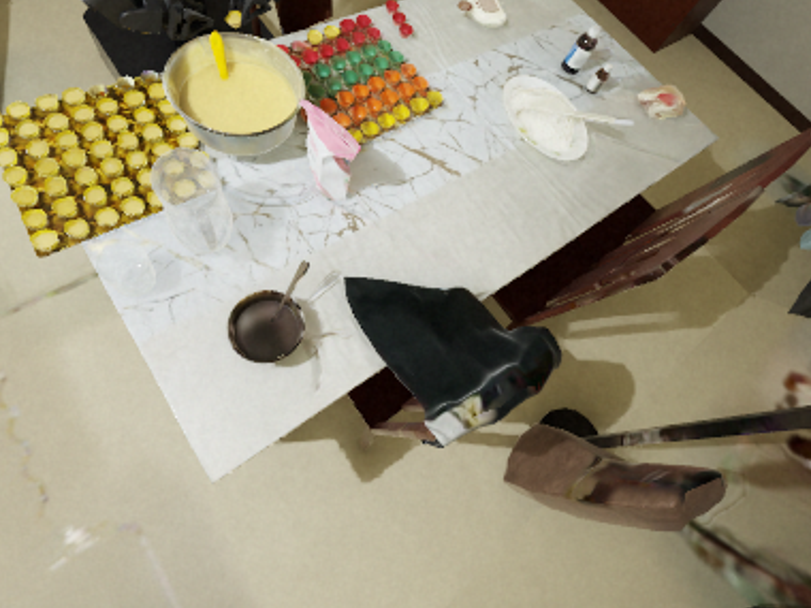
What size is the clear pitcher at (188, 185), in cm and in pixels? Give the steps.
True span ≈ 19.2 cm
Edges: (173, 149), (216, 251)
Span in the image = √((216 − 173)² + (251 − 149)²) = 111 px
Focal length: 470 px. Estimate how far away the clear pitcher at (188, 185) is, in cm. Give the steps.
Distance from the camera = focal length × true span ÷ span in the image = 470 × 19.2 ÷ 111 = 81.3 cm
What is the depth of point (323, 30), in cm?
124.6
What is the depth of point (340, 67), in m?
1.231
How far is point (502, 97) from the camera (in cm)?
129.2
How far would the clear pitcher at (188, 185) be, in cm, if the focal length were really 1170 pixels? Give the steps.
Distance from the camera = focal length × true span ÷ span in the image = 1170 × 19.2 ÷ 111 = 202.4 cm
